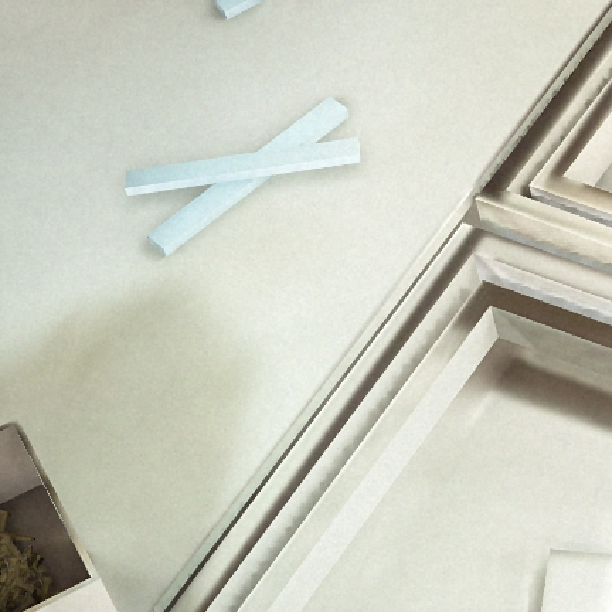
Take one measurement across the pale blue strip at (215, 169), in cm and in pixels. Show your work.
Physical size ≈ 12.1 cm
Edges: (124, 183), (359, 149)
Size in the image = √((359 − 124)² + (183 − 149)²) = 237 px
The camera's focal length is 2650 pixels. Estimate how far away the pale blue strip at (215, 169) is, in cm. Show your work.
Distance from the camera = focal length × physical size ÷ size in the image = 2650 × 12.1 ÷ 237 = 135.3 cm
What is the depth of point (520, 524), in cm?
121.3
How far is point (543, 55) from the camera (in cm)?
136.9
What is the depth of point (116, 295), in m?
1.306
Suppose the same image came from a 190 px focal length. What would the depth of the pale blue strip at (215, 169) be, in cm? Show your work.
Distance from the camera = focal length × physical size ÷ size in the image = 190 × 12.1 ÷ 237 = 9.7 cm
